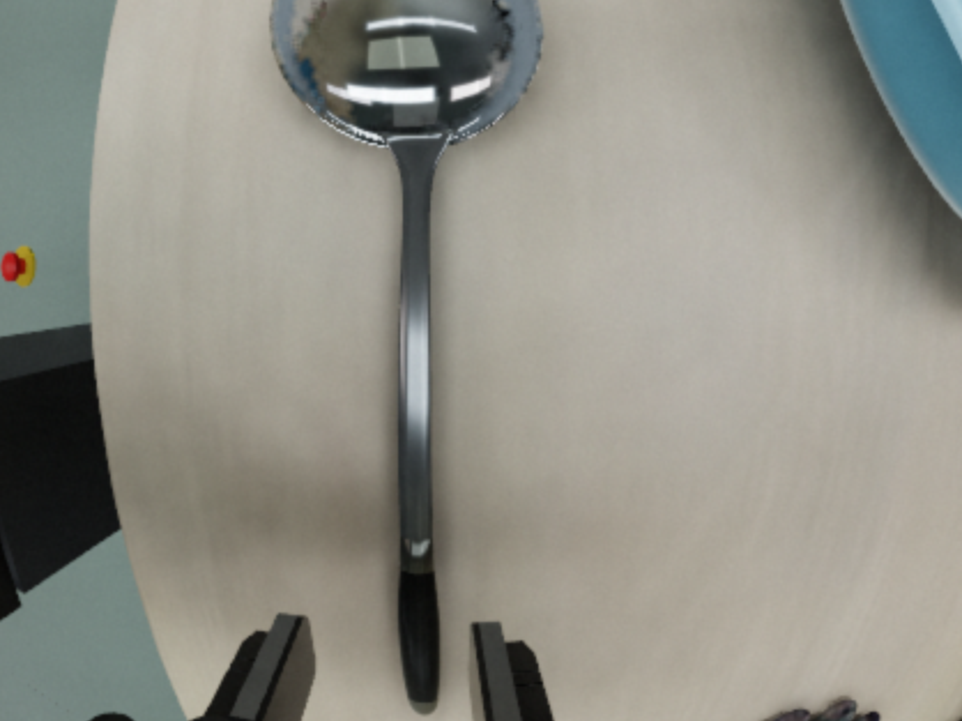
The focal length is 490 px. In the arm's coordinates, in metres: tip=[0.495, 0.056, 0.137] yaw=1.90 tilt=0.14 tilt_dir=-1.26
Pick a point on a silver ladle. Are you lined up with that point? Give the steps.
Silver ladle: at (454, 54)
Where the gripper would land: (419, 564)
Offset right in the picture ≈ 0.010 m
Offset up in the picture ≈ 0.155 m
Picture right, in the arm's axes = (cos(yaw), sin(yaw)) = (cos(1.90), sin(1.90)) = (-0.323, 0.946)
Picture up, in the arm's axes = (-sin(yaw), cos(yaw)) = (-0.946, -0.323)
Move = offset right × picture right + offset up × picture up = 0.010 × (-0.323, 0.946) + 0.155 × (-0.946, -0.323) = (-0.150, -0.041) m
New position = tip + move = (0.495, 0.056) + (-0.150, -0.041) = (0.345, 0.015) m
Distance to move = √((-0.150)² + (-0.041)²) = 0.156 m
Lined up (within 0.02 m)? 0.156 ≥ 0.02, so no
